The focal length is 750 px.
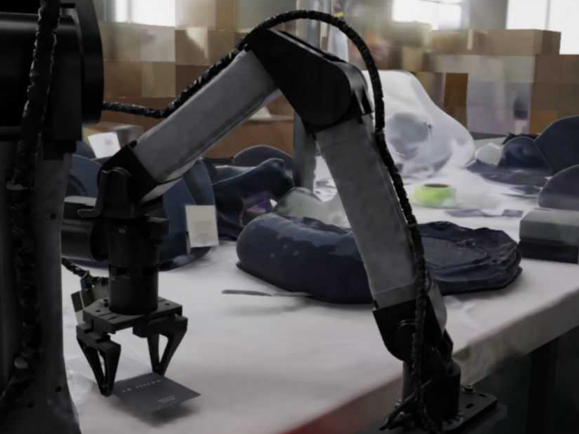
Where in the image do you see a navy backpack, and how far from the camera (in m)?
(339, 271), 1.239 m

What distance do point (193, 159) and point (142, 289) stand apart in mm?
164

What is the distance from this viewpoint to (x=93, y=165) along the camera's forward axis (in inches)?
65.77

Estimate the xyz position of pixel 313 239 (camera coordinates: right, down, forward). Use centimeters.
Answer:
(4.0, 3.8, 127.0)

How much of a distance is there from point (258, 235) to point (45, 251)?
38.25 inches

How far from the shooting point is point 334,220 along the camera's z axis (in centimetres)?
189.1

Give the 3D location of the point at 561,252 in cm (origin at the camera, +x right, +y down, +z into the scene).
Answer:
(57.5, 7.6, 158.0)

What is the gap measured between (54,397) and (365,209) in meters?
0.404

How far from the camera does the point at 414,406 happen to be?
79.6cm

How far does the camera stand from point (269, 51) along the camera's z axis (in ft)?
2.465

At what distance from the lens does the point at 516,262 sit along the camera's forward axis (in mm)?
1399

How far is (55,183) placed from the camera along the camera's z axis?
42.0 cm

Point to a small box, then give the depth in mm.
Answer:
[547, 244], 1592 mm

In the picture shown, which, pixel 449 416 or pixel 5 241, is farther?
pixel 449 416

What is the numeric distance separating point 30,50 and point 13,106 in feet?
0.101

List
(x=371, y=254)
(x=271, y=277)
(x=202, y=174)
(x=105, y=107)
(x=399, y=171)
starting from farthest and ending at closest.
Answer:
(x=399, y=171) > (x=202, y=174) > (x=271, y=277) > (x=105, y=107) > (x=371, y=254)

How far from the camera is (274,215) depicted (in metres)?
1.427

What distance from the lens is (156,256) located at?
0.881 meters

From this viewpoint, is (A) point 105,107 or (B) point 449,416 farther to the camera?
(A) point 105,107
